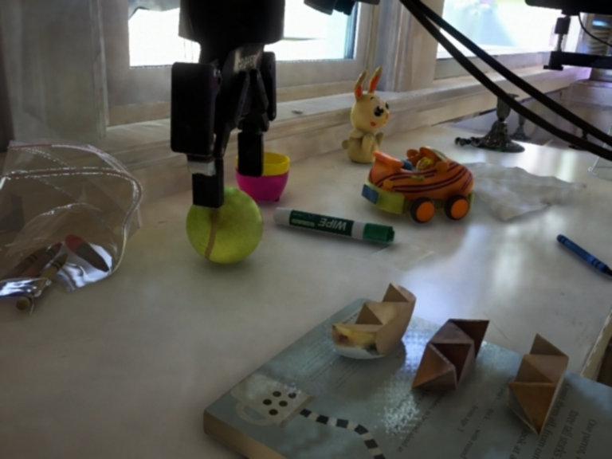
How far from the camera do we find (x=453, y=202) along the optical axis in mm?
597

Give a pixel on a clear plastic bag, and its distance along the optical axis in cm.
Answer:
[58, 227], 38.5 cm

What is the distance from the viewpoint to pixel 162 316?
1.277 ft

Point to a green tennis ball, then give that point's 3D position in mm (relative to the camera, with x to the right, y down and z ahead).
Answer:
[227,225], at (-61, -3, 439)

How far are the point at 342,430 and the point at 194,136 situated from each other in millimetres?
204

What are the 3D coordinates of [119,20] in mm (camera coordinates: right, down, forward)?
(-193, -216, 585)

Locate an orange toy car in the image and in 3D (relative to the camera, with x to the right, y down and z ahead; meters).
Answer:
(453, 186), at (0.156, -0.046, 0.602)

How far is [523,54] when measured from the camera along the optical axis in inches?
66.61

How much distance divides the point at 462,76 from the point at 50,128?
108.7cm

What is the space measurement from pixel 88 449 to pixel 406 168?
0.430 m

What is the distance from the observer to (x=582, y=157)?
37.23 inches

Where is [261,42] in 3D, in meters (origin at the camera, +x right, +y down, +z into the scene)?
(-0.031, -0.129, 0.392)

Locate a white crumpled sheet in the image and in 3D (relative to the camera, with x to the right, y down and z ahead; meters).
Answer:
(526, 194), at (0.270, -0.043, 0.693)

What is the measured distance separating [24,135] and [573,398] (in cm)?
45.2

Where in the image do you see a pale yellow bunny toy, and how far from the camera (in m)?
(369,107), 0.771 m

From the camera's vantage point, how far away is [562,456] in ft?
0.868

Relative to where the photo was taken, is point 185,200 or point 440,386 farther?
point 185,200

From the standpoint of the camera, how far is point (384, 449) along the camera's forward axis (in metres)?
0.262

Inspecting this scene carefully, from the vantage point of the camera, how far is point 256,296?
0.424 metres

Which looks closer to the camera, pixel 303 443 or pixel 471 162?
pixel 303 443

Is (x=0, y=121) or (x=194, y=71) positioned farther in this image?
(x=0, y=121)

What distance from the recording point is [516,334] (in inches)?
15.63
